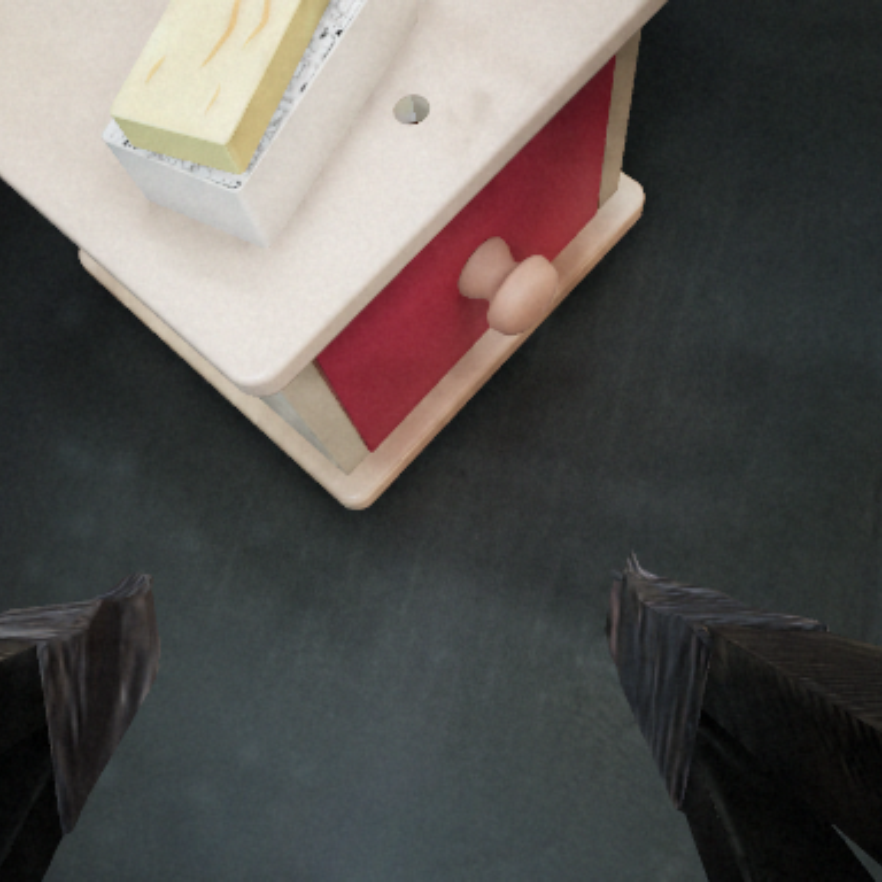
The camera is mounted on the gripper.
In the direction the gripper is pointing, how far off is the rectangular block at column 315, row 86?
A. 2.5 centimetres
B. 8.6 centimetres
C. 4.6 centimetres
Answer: B. 8.6 centimetres
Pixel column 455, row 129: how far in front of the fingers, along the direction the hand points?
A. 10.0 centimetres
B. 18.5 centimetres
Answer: A. 10.0 centimetres
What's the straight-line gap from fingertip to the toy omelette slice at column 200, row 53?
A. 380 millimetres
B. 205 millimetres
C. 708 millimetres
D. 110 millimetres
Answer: D. 110 millimetres
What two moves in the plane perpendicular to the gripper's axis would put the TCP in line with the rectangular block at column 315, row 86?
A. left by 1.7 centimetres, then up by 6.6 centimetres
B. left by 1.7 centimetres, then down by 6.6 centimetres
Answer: A. left by 1.7 centimetres, then up by 6.6 centimetres
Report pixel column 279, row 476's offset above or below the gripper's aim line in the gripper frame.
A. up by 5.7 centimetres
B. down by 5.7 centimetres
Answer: B. down by 5.7 centimetres
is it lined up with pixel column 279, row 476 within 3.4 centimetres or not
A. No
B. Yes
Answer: A. No
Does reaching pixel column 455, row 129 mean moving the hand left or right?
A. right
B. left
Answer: A. right
